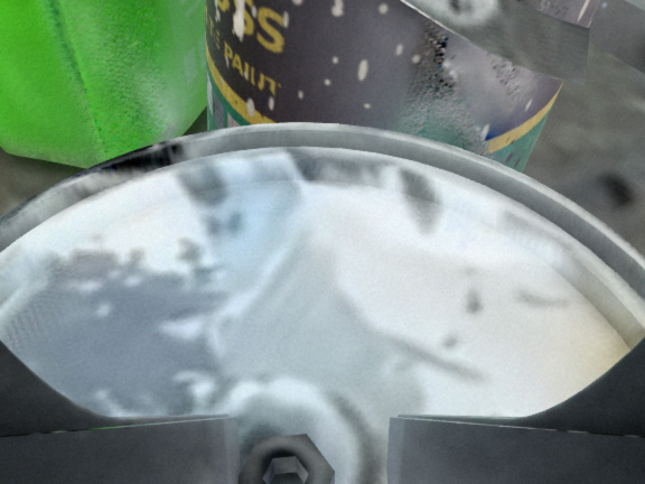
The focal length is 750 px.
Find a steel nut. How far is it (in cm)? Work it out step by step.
Location: (263, 453)
Endpoints: (247, 458), (325, 458)
Apparent size = 325 - 247 = 78 px
Physical size ≈ 1.2 cm
Distance from the camera = focal length · physical size / apparent size = 750 · 1.2 / 78 = 11.5 cm
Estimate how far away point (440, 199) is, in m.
0.167
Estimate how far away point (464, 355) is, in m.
0.143
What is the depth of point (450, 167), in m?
0.173
